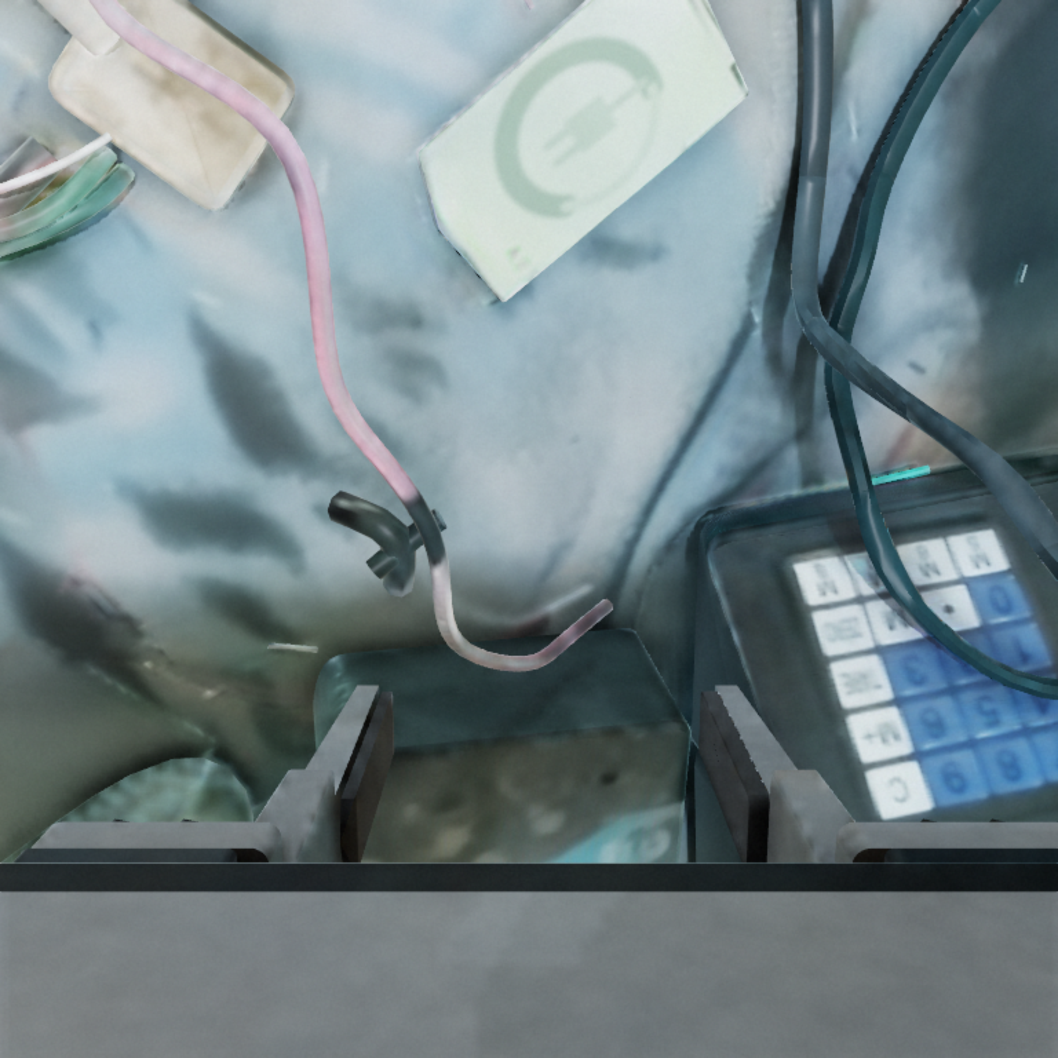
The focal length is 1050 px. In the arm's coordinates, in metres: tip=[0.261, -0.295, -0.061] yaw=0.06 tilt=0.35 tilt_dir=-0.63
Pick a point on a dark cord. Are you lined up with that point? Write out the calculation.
Dark cord: at (838, 401)
Spot straight below the gripper: (516, 660)
Gap right in the picture ~ 0.081 m
Gap up in the picture ~ 0.043 m
Picture right, in the arm's axes = (cos(yaw), sin(yaw)) = (cos(0.06), sin(0.06)) = (0.998, 0.060)
Picture up, in the arm's axes = (-sin(yaw), cos(yaw)) = (-0.060, 0.998)
Move = gap right * picture right + gap up * picture up = 0.081 * (0.998, 0.060) + 0.043 * (-0.060, 0.998) = (0.078, 0.048) m
Goal = tip + move = (0.261, -0.295) + (0.078, 0.048) = (0.339, -0.247) m
Length of the move = sqrt(0.078**2 + 0.048**2) = 0.092 m
Lined up (within 0.02 m)? 0.092 >= 0.02, so no
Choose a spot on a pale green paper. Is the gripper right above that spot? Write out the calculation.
Pale green paper: at (630, 126)
Spot straight below the gripper: (516, 660)
Gap right in the picture ~ 0.035 m
Gap up in the picture ~ 0.101 m
Picture right, in the arm's axes = (cos(yaw), sin(yaw)) = (cos(0.06), sin(0.06)) = (0.998, 0.060)
Picture up, in the arm's axes = (-sin(yaw), cos(yaw)) = (-0.060, 0.998)
Move = gap right * picture right + gap up * picture up = 0.035 * (0.998, 0.060) + 0.101 * (-0.060, 0.998) = (0.029, 0.103) m
Goal = tip + move = (0.261, -0.295) + (0.029, 0.103) = (0.290, -0.192) m
Length of the move = sqrt(0.029**2 + 0.103**2) = 0.107 m
Lined up (within 0.02 m)? 0.107 >= 0.02, so no
